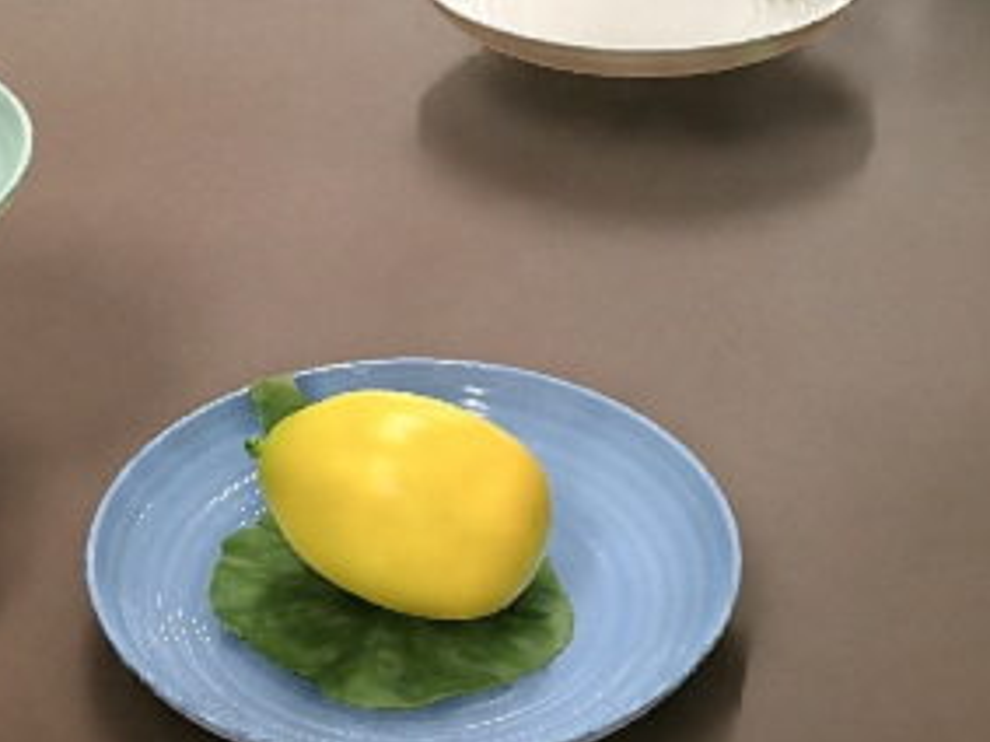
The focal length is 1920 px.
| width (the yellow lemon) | 6.3 centimetres |
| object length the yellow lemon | 8.9 centimetres |
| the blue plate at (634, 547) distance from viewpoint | 61.0 centimetres |
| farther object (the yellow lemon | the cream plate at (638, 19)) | the cream plate |
